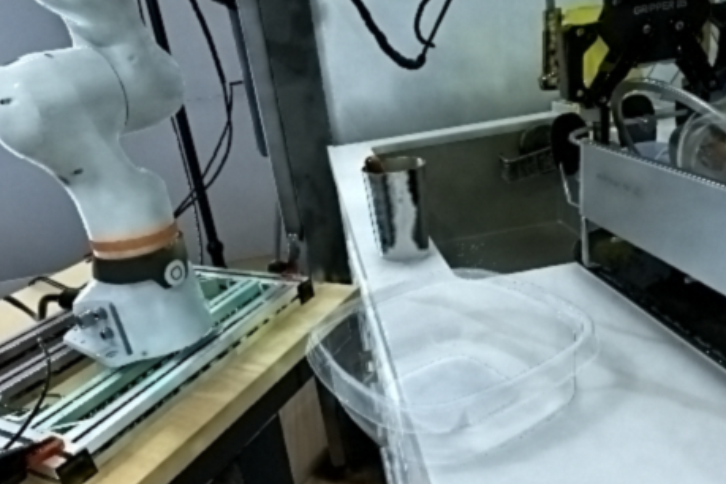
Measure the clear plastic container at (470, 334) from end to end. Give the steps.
Real span: about 16.3 cm
Edge pixels: (344, 409), (579, 308)
Span in pixels = sqrt((579 - 344)^2 + (409 - 308)^2) = 256 px
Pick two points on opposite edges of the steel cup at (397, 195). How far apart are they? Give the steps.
Real span: about 11.4 cm
Edge pixels: (391, 158), (408, 260)
Span in pixels = sqrt((408 - 391)^2 + (260 - 158)^2) = 103 px
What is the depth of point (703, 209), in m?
0.352
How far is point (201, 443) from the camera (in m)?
0.748
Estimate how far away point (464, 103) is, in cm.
127.9
